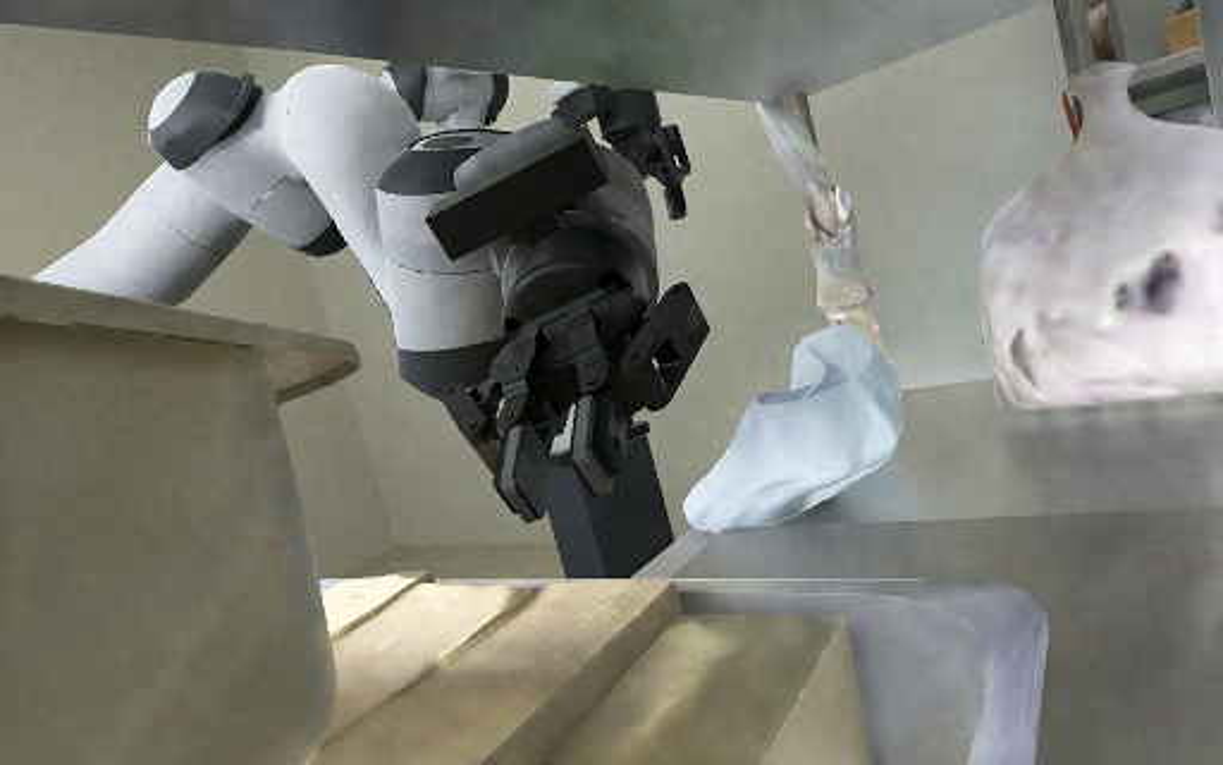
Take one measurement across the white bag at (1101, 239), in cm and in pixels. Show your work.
Physical span ≈ 32.8 cm
Endpoints: (1101, 62), (1101, 405)
Span in pixels = 405 - 62 = 343 px
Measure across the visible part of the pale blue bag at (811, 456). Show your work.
Physical span ≈ 11.2 cm
Endpoints: (748, 406), (848, 485)
Span in pixels = √((848 - 748)² + (485 - 406)²) = 127 px
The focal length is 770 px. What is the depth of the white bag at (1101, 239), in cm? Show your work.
Distance = focal length × physical span / span in pixels = 770 × 32.8 / 343 = 73.6 cm
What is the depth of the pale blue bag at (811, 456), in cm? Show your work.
Distance = focal length × physical span / span in pixels = 770 × 11.2 / 127 = 67.9 cm
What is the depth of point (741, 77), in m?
0.83
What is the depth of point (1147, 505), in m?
0.52
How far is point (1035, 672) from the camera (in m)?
0.22
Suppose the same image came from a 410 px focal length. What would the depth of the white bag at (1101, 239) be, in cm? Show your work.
Distance = focal length × physical span / span in pixels = 410 × 32.8 / 343 = 39.2 cm
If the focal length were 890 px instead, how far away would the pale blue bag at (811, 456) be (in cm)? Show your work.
Distance = focal length × physical span / span in pixels = 890 × 11.2 / 127 = 78.5 cm
